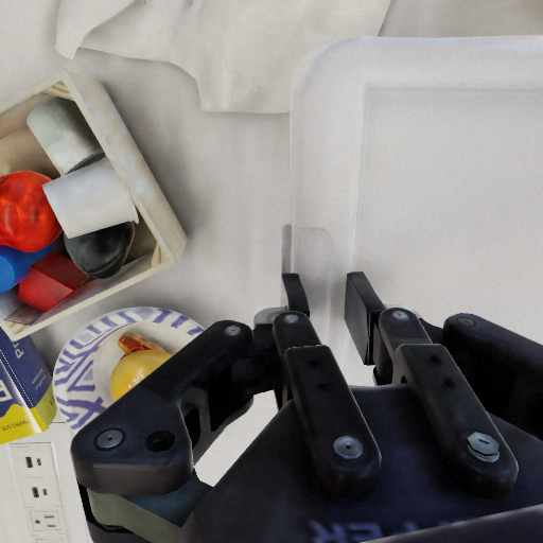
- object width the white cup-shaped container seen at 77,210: 46 millimeters
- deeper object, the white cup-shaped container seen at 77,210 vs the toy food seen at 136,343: The toy food
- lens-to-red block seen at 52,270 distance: 309 millimeters
